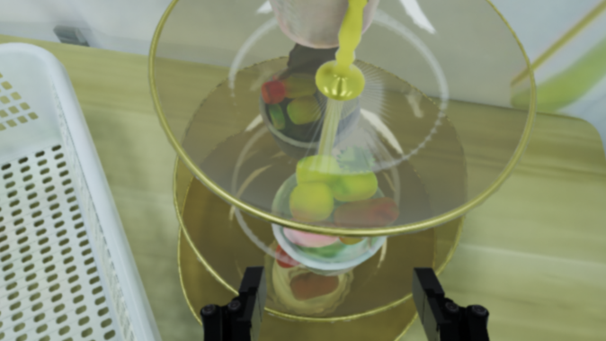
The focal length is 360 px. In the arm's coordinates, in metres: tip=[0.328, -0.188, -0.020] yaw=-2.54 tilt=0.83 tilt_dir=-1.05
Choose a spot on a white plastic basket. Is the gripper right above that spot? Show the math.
White plastic basket: pixel (96, 202)
Going straight down, the gripper lands at: (327, 292)
Offset right in the picture ≈ -0.161 m
Offset up in the picture ≈ 0.061 m
Picture right, in the arm's axes = (cos(yaw), sin(yaw)) = (cos(-2.54), sin(-2.54)) = (-0.824, -0.566)
Picture up, in the arm's axes = (-sin(yaw), cos(yaw)) = (0.566, -0.824)
Move = offset right × picture right + offset up × picture up = -0.161 × (-0.824, -0.566) + 0.061 × (0.566, -0.824) = (0.167, 0.041) m
Goal = tip + move = (0.328, -0.188) + (0.167, 0.041) = (0.495, -0.147) m
Length of the move = √(0.167² + 0.041²) = 0.172 m
Lined up (within 0.02 m)? 0.172 ≥ 0.02, so no
